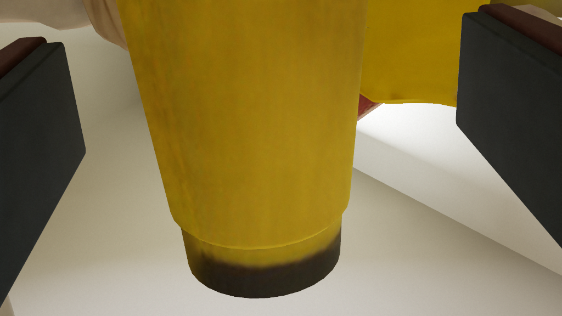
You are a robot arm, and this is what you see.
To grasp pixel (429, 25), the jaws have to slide right.
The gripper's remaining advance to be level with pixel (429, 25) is 15 cm.
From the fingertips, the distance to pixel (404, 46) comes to 18 cm.
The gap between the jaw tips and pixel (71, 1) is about 34 cm.
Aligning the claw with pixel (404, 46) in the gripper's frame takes 7 cm right and 4 cm down.
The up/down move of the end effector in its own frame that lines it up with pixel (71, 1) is 5 cm down.
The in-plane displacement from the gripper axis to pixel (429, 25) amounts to 7 cm right and 3 cm down.
